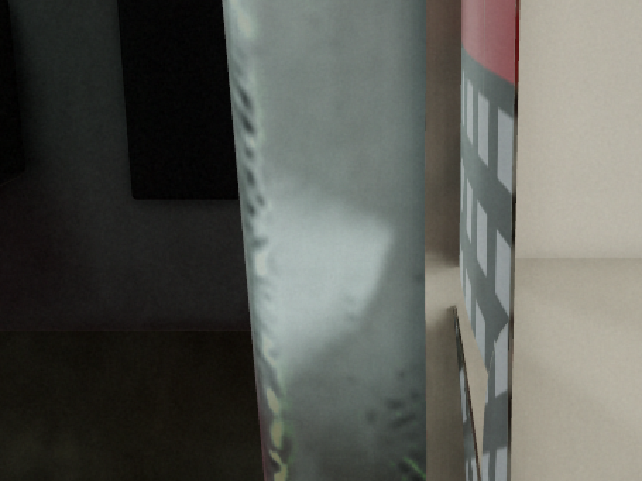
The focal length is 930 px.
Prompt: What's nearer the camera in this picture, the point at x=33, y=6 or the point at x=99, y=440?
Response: the point at x=33, y=6

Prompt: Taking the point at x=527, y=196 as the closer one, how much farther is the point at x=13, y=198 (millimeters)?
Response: 704 millimeters

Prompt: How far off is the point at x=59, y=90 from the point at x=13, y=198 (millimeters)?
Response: 107 millimeters

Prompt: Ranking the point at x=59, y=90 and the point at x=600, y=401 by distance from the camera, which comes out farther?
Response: the point at x=59, y=90

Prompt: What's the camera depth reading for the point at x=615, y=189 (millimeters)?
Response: 147 millimeters

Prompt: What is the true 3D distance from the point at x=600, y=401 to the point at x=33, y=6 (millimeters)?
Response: 754 millimeters

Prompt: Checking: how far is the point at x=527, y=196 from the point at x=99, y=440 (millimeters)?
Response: 1062 millimeters

